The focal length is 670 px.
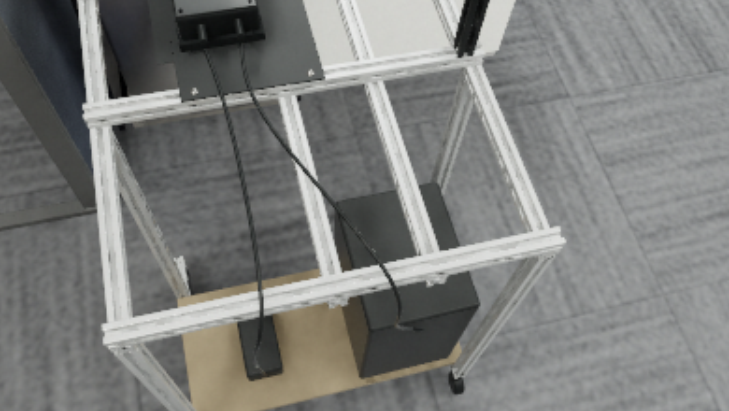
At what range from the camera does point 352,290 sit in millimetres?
649

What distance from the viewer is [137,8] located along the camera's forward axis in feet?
3.763

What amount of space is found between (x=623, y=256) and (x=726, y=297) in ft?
0.702

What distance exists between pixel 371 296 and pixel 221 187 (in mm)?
580

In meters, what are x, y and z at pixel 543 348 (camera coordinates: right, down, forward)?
(0.338, 0.271, 1.252)

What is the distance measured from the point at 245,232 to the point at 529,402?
0.631 metres

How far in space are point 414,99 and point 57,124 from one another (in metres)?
0.750

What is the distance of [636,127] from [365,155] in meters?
0.624

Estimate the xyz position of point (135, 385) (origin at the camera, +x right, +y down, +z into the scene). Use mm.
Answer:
(-404, 319, 1177)

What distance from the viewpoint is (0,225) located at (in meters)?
1.291

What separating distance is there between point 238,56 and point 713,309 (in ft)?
3.484

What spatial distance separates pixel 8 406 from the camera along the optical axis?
1.148 meters

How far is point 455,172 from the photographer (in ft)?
4.689

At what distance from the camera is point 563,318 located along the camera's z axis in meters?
1.283

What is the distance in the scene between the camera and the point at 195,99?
743 mm

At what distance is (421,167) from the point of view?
4.696 feet

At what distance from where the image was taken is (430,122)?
4.886 feet

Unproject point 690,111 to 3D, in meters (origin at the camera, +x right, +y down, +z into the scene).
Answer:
(0.756, -0.218, 1.548)
